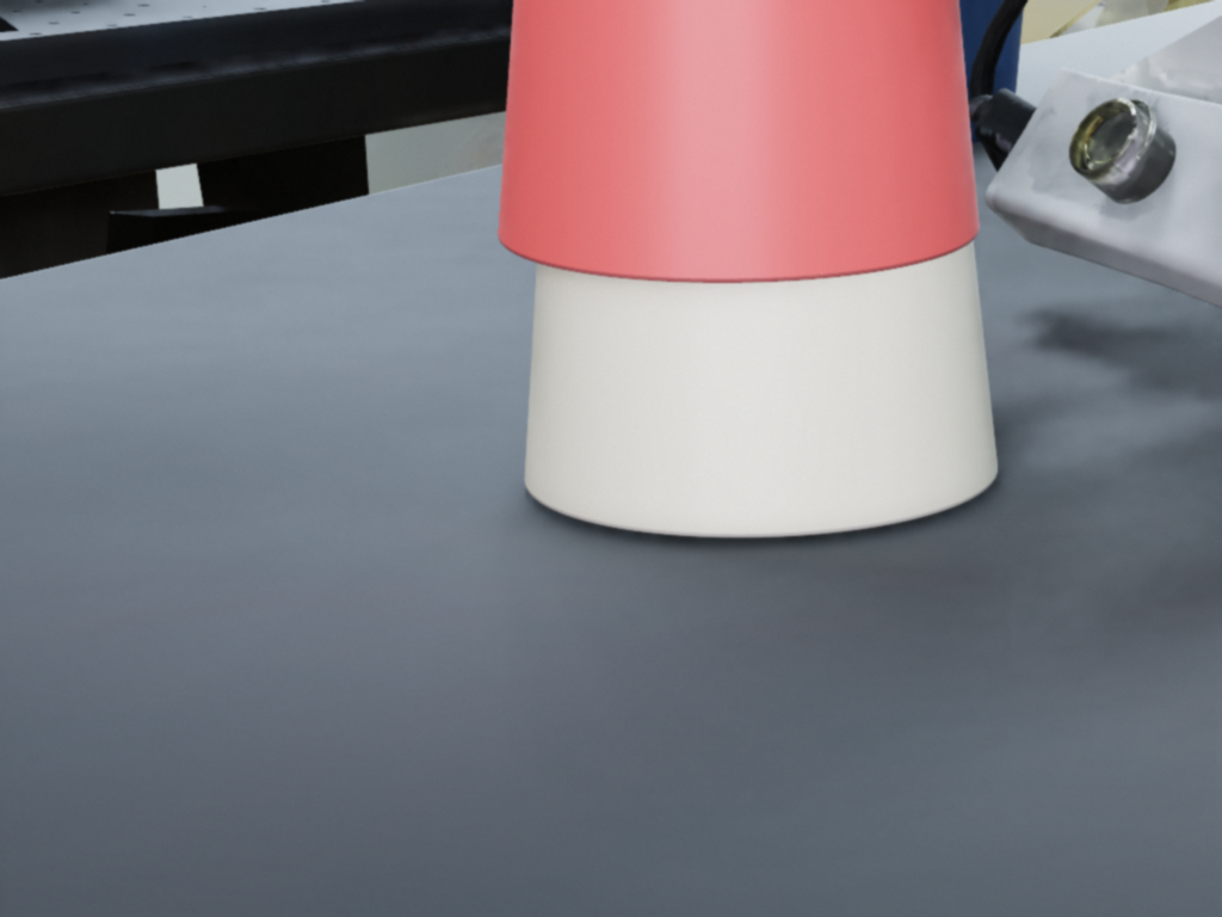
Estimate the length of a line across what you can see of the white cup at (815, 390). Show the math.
Real size ~ 8.3 cm
Endpoints: (528, 406), (987, 382)
Apparent size = sqrt((987 - 528)**2 + (406 - 382)**2) = 460 px
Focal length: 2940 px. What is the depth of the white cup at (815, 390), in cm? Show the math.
Distance from the camera = focal length * real size / apparent size = 2940 * 8.3 / 460 = 53.0 cm
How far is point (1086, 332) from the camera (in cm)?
66.2
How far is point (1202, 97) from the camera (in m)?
0.62
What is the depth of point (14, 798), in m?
0.40
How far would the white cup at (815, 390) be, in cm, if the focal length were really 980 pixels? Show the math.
Distance from the camera = focal length * real size / apparent size = 980 * 8.3 / 460 = 17.7 cm
